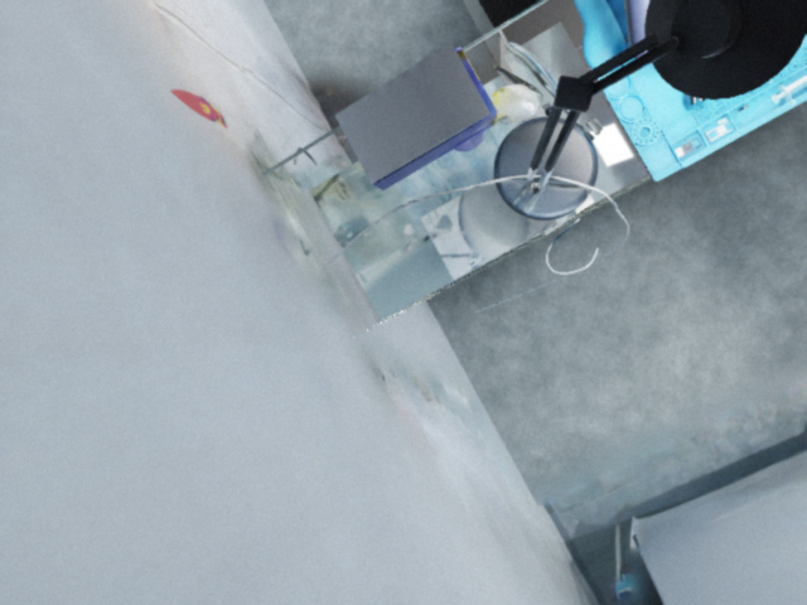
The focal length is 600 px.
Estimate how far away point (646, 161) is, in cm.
86.8
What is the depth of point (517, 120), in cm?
89.0
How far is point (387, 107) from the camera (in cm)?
82.9
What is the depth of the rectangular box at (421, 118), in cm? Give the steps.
Physical span ~ 19.9 cm
Edge pixels: (356, 156), (481, 84)
Span in the image = sqrt((481 - 356)**2 + (156 - 84)**2) = 144 px
Distance from the camera = focal length * physical span / span in the image = 600 * 19.9 / 144 = 82.9 cm
